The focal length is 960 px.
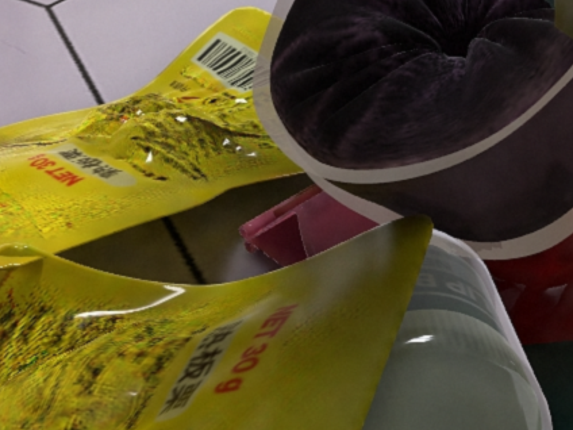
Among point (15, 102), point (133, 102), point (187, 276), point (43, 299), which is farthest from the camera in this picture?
point (15, 102)

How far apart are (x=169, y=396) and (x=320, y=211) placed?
0.06 meters

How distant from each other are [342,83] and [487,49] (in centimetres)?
2.3

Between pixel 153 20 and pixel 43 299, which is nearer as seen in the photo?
pixel 43 299

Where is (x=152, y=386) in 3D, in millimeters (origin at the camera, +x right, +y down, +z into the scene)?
(-19, 25, 142)

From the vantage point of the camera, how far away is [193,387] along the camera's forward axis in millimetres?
135

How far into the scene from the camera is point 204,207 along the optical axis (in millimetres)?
218

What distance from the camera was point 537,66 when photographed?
133mm

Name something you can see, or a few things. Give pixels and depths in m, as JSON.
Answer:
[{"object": "yellow snack packet", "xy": [202, 135], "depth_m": 0.212}]

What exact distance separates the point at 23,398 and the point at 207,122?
8.6 cm

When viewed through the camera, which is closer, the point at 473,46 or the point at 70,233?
the point at 473,46

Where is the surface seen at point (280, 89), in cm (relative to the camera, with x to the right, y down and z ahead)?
(-0.1, -2.0, 15.6)

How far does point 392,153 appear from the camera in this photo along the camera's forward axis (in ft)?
0.45

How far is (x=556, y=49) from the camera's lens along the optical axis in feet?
0.43

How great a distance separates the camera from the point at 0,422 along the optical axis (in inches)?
5.79

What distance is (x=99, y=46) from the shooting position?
0.937ft

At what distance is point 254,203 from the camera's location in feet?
0.71
